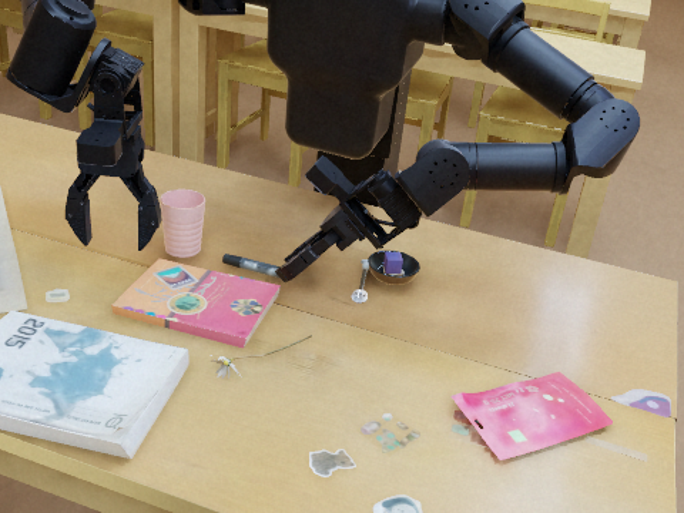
<question>What's the distance from my viewpoint to the pink cup at column 185, row 232?
A) 46 cm B) 81 cm C) 144 cm D) 26 cm</question>
<answer>C) 144 cm</answer>
<question>Tell me the distance from the viewpoint to the pink packet at column 557, row 406.
A) 119 cm B) 215 cm C) 36 cm D) 65 cm</question>
<answer>A) 119 cm</answer>
<question>Which sits further from the lens, pixel column 517, row 384 or the dish at column 375, row 260?
A) the dish at column 375, row 260 B) pixel column 517, row 384</question>
<answer>A) the dish at column 375, row 260</answer>
<question>need distance the dish at column 375, row 260 to the pink packet at column 557, row 406
A) 91 cm B) 64 cm C) 129 cm D) 45 cm</question>
<answer>D) 45 cm</answer>
<question>Estimate how far the pink cup at column 185, row 232 lies from pixel column 388, row 262 in the physical scene.
A) 36 cm B) 56 cm C) 87 cm</question>
<answer>A) 36 cm</answer>
<question>Between pixel column 304, row 138 and pixel column 485, row 19, which is further from where the shot was taken?
A) pixel column 485, row 19 B) pixel column 304, row 138</question>
<answer>B) pixel column 304, row 138</answer>
